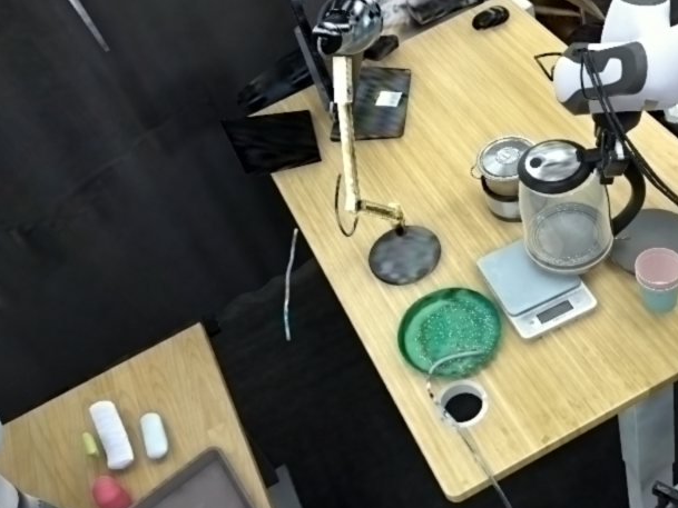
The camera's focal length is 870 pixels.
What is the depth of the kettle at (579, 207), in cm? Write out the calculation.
True size: about 21.8 cm
Edge pixels: (520, 207), (642, 207)
Size in pixels = 642 - 520 = 122 px
Depth = focal length * true size / size in pixels = 870 * 21.8 / 122 = 155.5 cm
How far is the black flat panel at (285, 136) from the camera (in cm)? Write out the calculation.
True size: about 20.2 cm
Edge pixels: (233, 149), (315, 130)
Size in pixels = sqrt((315 - 233)^2 + (149 - 130)^2) = 84 px
Depth = focal length * true size / size in pixels = 870 * 20.2 / 84 = 209.2 cm
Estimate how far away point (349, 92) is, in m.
1.46
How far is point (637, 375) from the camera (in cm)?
143.6
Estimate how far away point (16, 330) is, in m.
2.45
